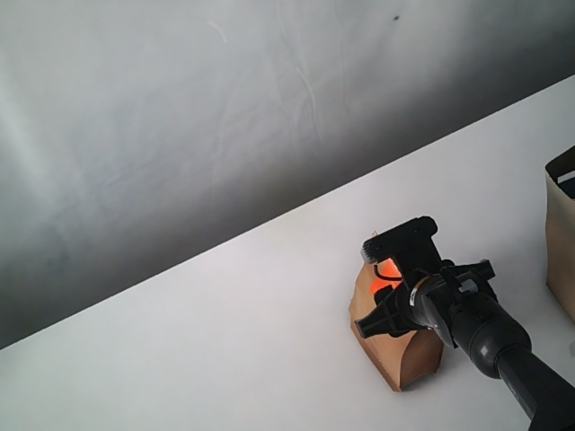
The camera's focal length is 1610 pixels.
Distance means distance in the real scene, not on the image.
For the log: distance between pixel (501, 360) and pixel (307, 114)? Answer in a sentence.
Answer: The vector from pixel (501, 360) to pixel (307, 114) has a length of 75 centimeters.
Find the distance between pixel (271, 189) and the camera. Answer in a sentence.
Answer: From the viewpoint of this photo, pixel (271, 189) is 227 centimeters away.
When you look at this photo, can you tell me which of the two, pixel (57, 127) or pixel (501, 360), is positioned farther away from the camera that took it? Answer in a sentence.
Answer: Between pixel (501, 360) and pixel (57, 127), the one that lies farther from the camera is pixel (57, 127).
